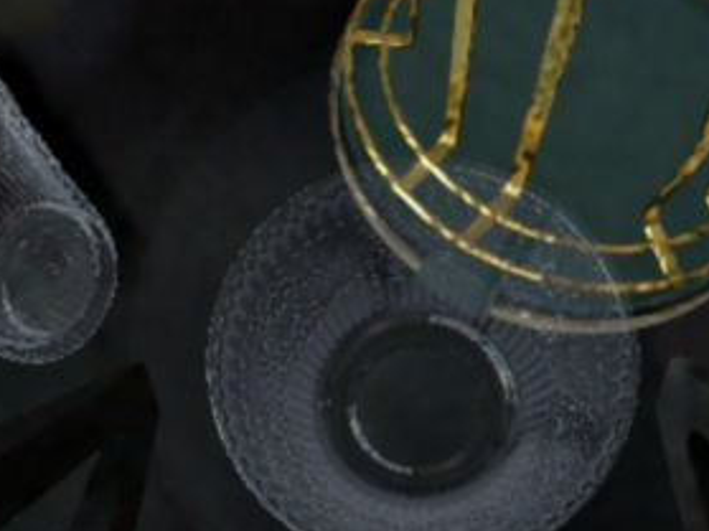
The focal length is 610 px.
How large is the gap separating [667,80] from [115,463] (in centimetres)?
24.5

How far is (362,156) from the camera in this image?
216mm

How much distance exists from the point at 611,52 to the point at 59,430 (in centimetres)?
24.6

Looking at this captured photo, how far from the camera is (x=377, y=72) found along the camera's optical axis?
9.39 inches

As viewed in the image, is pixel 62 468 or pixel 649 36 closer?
pixel 62 468

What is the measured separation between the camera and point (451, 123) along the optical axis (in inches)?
7.19

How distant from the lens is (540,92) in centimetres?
13.7

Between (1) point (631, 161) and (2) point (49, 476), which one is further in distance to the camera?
(1) point (631, 161)

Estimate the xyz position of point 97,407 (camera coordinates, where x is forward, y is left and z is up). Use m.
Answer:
(0.094, 0.043, -0.025)

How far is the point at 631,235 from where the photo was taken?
0.674ft

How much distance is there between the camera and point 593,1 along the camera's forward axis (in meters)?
0.244

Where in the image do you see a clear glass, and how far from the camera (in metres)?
(31,260), 0.157 metres

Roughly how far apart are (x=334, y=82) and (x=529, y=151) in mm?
97

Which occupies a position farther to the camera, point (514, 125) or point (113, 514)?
point (514, 125)

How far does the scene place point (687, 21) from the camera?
9.29 inches

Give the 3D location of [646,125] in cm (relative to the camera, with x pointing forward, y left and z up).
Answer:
(22.0, -11.8, 5.3)

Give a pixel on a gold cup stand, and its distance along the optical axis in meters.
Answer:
(567,85), 0.229 meters

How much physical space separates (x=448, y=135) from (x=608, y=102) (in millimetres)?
85

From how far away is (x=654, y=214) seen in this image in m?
0.174
